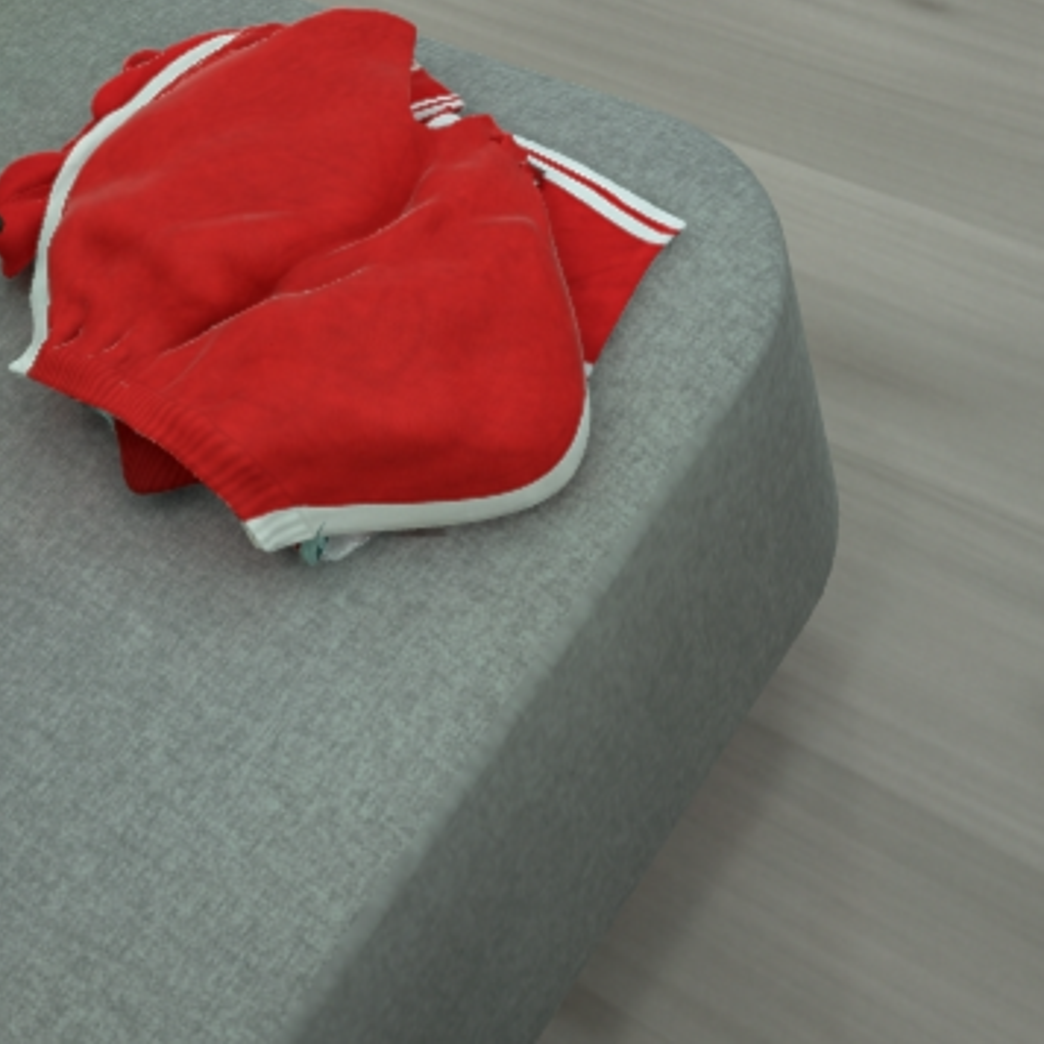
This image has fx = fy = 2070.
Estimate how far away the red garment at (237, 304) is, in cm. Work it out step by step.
Physical span ≈ 22.8 cm
Edge pixels: (23, 353), (550, 235)
Span in pixels = sqrt((550 - 23)^2 + (353 - 235)^2) = 540 px
Distance = focal length * physical span / span in pixels = 2070 * 22.8 / 540 = 87.4 cm
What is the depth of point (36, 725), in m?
0.839
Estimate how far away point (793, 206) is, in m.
1.333
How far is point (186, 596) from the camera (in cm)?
85.7
